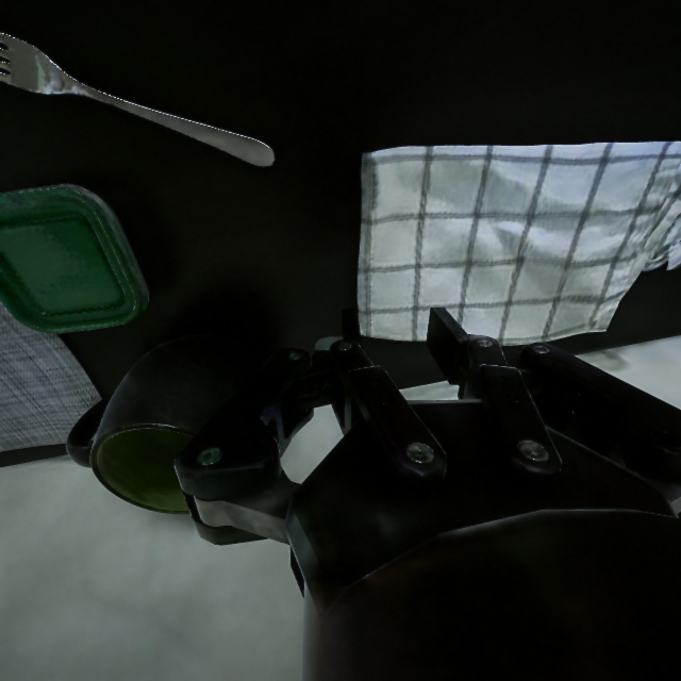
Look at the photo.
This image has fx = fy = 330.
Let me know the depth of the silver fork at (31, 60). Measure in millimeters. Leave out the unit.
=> 179
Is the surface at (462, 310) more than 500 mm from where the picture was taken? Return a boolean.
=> false
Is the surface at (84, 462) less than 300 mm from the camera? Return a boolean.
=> true
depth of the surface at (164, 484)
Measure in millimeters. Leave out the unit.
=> 243
